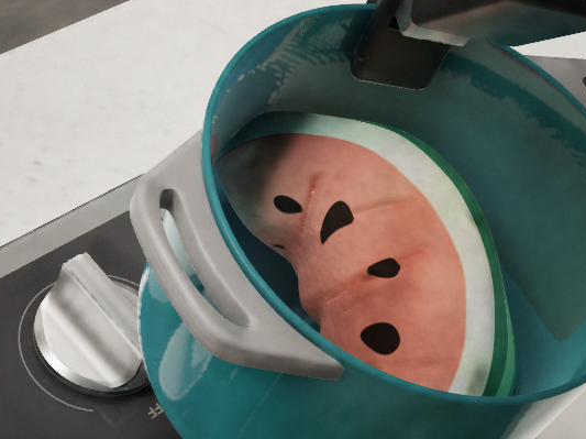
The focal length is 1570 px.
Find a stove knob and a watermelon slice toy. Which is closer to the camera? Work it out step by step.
Stove knob: pixel (89, 326), depth ≈ 46.5 cm
Watermelon slice toy: pixel (376, 205), depth ≈ 40.0 cm
Comparison: 40.0 < 46.5
Answer: watermelon slice toy
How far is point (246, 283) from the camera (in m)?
0.333
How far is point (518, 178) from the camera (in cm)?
42.3
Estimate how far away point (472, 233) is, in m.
0.398
